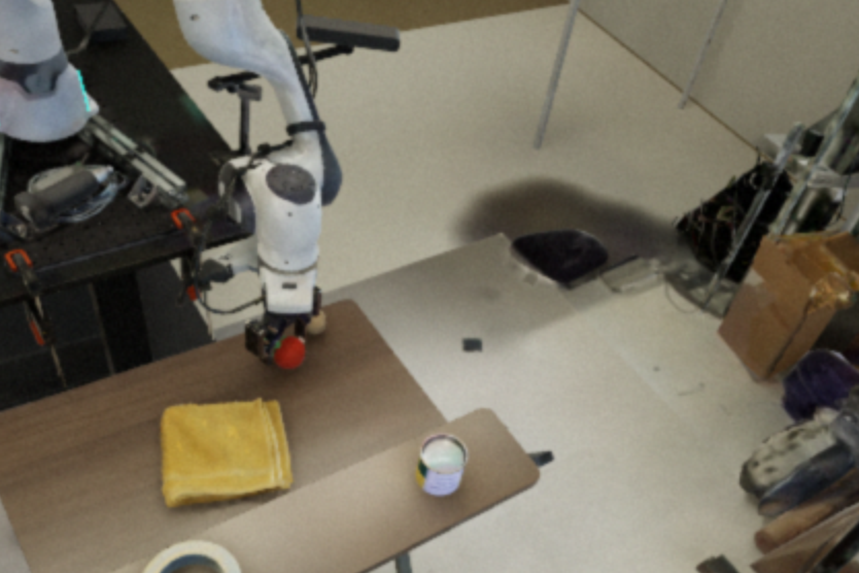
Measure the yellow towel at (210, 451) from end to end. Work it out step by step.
Real span: about 17.7 cm
Edges: (163, 457), (286, 442)
Apparent span = sqrt((286 - 163)^2 + (457 - 442)^2) = 124 px
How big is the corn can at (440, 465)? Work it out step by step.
Real span: about 8.2 cm
Edges: (435, 494), (447, 435)
Apparent span = sqrt((447 - 435)^2 + (494 - 435)^2) = 60 px
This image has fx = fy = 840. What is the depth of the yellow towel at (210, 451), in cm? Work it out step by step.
Depth = focal length * real span / apparent span = 840 * 17.7 / 124 = 119.9 cm
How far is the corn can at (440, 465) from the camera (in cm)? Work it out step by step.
Depth = focal length * real span / apparent span = 840 * 8.2 / 60 = 114.8 cm
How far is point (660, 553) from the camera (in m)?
2.165
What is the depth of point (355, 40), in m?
1.444
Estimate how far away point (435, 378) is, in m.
2.392
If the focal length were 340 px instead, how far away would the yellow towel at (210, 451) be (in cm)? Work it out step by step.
Depth = focal length * real span / apparent span = 340 * 17.7 / 124 = 48.5 cm
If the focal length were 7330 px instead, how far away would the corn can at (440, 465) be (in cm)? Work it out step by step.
Depth = focal length * real span / apparent span = 7330 * 8.2 / 60 = 1001.8 cm
